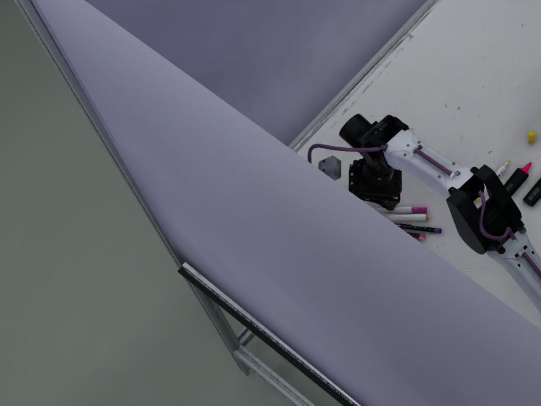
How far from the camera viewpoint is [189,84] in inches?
52.97

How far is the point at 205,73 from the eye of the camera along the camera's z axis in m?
2.02

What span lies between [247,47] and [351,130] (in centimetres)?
25.0

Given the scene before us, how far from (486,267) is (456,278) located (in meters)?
1.01

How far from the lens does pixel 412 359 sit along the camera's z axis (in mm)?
1547

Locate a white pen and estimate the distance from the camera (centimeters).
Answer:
(400, 217), 221.2 centimeters

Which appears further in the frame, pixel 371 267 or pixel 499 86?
pixel 499 86

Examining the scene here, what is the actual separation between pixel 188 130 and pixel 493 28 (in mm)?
1108

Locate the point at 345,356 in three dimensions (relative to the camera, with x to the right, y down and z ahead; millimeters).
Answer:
(127, 261, 1866)

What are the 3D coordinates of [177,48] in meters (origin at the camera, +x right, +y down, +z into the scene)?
(-0.161, -0.269, 1.914)

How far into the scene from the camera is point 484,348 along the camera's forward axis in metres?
1.27

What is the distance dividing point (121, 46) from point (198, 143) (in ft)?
0.57

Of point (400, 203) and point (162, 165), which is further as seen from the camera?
point (400, 203)

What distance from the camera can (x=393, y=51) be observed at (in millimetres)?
2424

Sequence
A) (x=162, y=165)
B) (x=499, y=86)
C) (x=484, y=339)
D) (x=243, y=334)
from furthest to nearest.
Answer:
(x=243, y=334)
(x=499, y=86)
(x=162, y=165)
(x=484, y=339)

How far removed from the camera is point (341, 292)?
5.119ft

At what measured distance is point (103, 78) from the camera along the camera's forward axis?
165.5 cm

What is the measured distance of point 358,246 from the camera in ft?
4.37
